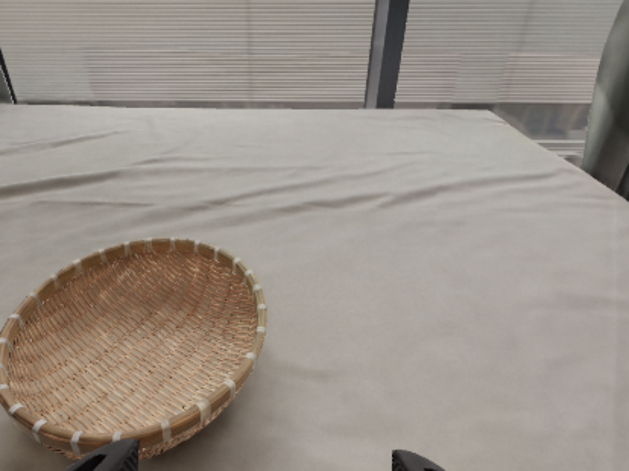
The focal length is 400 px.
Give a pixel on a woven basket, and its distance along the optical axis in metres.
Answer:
(201,412), 0.346 metres

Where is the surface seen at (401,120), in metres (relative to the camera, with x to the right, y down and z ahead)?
(0.278, -0.379, 1.293)

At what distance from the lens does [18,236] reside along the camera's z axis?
2.144 feet

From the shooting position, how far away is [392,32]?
1.290m

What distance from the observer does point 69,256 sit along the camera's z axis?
62.5 centimetres

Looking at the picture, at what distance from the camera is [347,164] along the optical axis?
98.1 centimetres

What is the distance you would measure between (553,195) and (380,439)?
2.356 feet

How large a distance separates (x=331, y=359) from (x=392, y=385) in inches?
2.90

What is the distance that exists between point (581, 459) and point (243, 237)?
1.673 ft

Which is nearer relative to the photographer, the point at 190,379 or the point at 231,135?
the point at 190,379

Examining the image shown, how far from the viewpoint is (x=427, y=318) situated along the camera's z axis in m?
0.575

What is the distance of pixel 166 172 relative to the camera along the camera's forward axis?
2.906 feet

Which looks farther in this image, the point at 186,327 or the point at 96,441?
the point at 186,327

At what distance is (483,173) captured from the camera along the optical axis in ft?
3.193

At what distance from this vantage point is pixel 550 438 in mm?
449

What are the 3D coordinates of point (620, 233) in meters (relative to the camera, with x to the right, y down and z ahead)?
(0.556, -0.011, 0.795)

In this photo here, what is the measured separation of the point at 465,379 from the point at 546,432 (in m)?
0.083

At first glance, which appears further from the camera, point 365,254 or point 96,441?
point 365,254
